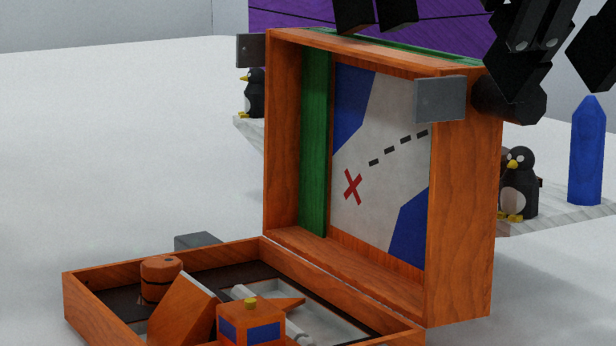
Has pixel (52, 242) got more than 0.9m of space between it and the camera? no
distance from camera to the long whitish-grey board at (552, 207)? about 0.423m
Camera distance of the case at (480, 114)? about 0.351m
